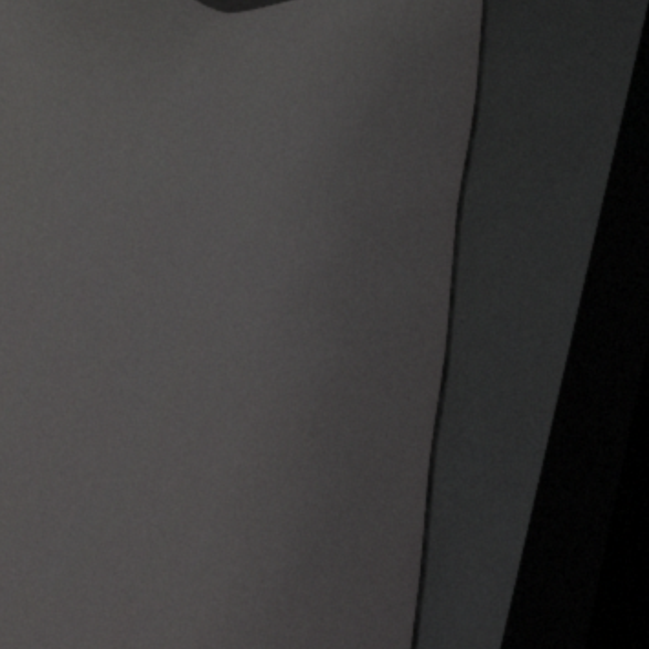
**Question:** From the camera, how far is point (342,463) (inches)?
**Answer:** 13.2 in.

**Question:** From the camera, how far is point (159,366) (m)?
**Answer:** 0.374 m.

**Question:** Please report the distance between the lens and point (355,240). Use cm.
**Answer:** 36.7 cm.

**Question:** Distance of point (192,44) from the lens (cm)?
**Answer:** 44.1 cm.

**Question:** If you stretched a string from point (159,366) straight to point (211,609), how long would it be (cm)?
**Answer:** 6.7 cm.

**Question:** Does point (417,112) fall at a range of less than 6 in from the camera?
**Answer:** Nope.

